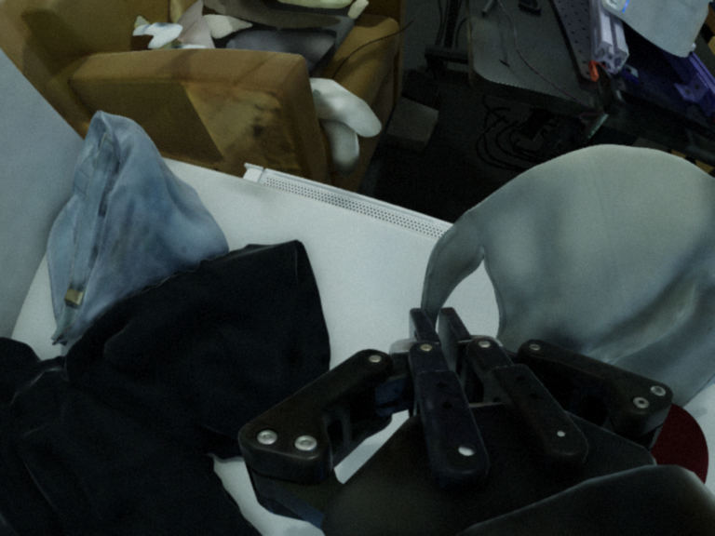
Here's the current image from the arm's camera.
range the blue grey clothing at (130,214) to point (468,145) = 123.5 cm
point (640,450) depth value = 6.3 cm
excess range of point (202,71) relative to point (134,182) = 29.4 cm
